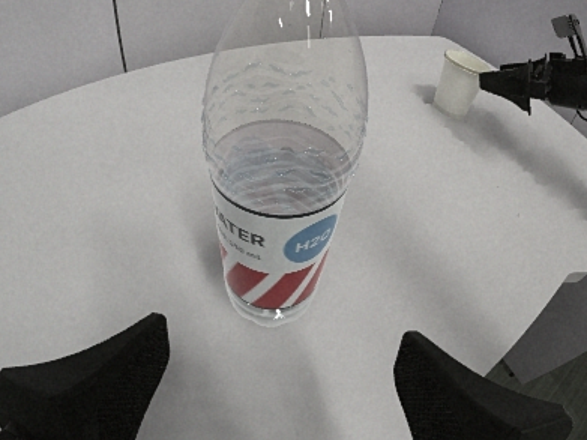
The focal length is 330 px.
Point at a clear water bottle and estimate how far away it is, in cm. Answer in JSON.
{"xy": [290, 147], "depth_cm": 9.9}
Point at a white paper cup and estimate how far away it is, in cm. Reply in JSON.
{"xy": [460, 71], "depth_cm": 38.3}
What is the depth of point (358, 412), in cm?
18.5
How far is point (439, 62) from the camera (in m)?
0.596
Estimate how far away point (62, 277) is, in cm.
22.2
